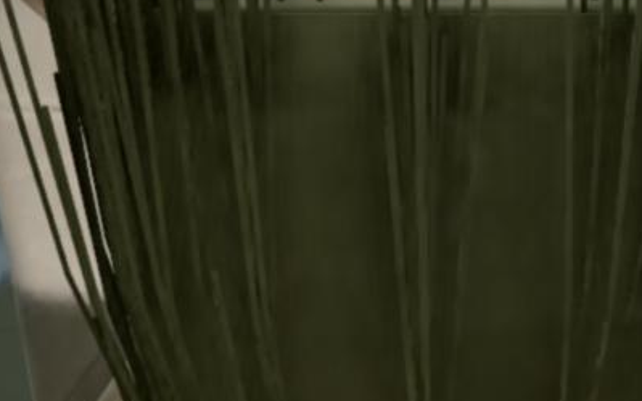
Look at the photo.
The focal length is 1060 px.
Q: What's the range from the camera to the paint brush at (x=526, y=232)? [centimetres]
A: ~6 centimetres
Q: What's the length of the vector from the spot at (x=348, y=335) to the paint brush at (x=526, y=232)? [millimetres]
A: ~12 millimetres
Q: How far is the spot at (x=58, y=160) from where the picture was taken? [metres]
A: ~0.06 metres
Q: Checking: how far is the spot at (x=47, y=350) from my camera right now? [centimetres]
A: ~64 centimetres
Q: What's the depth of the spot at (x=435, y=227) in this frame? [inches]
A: ~2 inches
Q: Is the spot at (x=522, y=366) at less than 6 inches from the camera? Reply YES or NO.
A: YES
